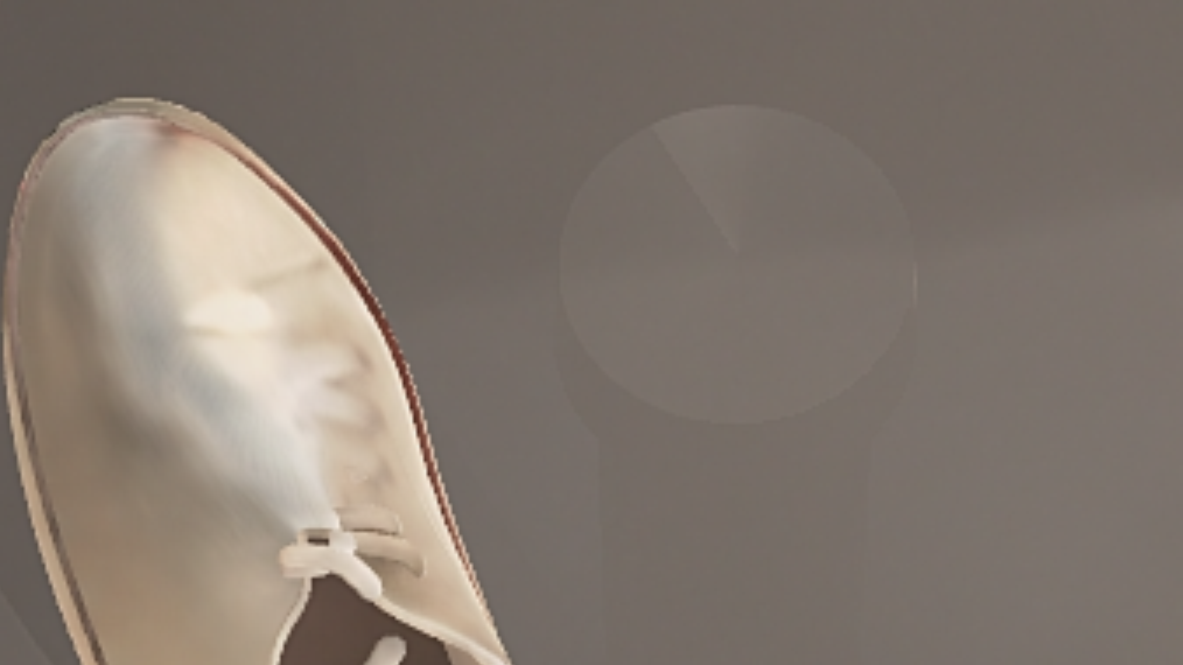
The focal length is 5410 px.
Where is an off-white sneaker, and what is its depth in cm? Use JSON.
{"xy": [292, 474], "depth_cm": 101.5}
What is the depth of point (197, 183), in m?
1.054
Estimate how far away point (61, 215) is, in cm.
105.1
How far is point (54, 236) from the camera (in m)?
1.050
